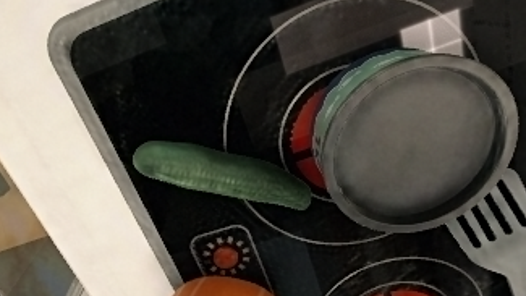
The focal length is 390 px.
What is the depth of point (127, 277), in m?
0.203
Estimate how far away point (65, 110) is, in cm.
16.5
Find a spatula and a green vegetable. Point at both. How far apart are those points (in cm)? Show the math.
Spatula: pixel (518, 246), depth ≈ 17.0 cm
Green vegetable: pixel (151, 159), depth ≈ 15.2 cm
Gap in the image plane ≈ 16.1 cm
Depth gap = 17.0 - 15.2 = 1.8 cm
Straight-line distance = sqrt(gap in the image plane^2 + depth gap^2) = sqrt(16.1^2 + 1.8^2) = 16.2 cm
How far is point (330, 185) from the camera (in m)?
0.142
